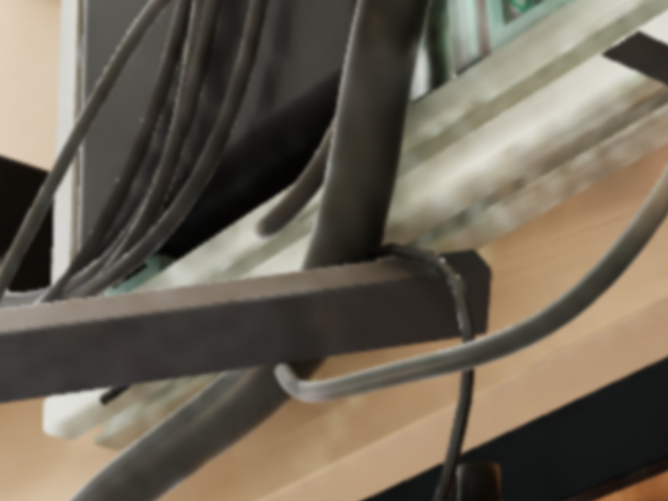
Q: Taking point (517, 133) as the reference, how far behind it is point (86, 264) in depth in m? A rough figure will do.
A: 0.15
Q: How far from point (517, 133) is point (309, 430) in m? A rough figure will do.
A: 0.16
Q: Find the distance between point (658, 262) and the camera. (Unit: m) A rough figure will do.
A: 0.53
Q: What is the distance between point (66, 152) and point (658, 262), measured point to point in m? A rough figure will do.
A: 0.23
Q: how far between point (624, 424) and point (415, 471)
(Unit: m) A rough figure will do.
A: 0.77
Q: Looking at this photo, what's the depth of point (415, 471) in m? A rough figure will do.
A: 0.64
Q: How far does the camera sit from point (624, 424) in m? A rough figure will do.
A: 1.39
